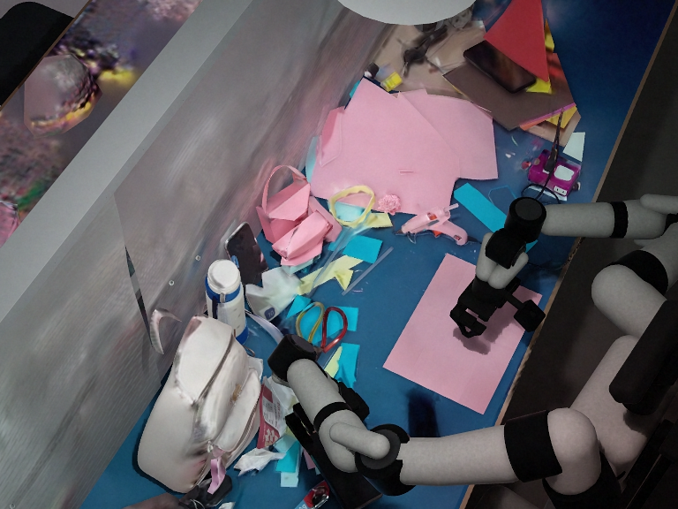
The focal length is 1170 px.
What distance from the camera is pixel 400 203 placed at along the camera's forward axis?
8.011 ft

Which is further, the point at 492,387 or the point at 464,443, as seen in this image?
the point at 492,387

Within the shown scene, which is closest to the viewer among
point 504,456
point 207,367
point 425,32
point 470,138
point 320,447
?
point 504,456

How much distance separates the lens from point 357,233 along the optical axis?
94.59 inches

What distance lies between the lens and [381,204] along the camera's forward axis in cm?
242.0

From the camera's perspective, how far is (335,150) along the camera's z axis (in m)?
2.485

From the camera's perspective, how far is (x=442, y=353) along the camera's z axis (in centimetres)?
225.5

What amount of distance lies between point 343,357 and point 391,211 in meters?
0.354

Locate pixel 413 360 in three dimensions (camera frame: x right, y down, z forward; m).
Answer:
(0.143, 0.202, 2.244)

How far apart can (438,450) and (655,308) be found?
418 millimetres

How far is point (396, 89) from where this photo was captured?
8.597 ft

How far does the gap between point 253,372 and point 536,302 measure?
612 millimetres

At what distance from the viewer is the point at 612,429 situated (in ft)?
5.414

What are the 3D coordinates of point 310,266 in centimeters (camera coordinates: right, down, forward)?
(-5.8, 2.4, 235.3)

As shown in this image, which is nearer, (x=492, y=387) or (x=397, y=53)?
(x=492, y=387)

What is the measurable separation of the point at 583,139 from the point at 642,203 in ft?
1.893

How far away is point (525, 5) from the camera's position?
2.770m
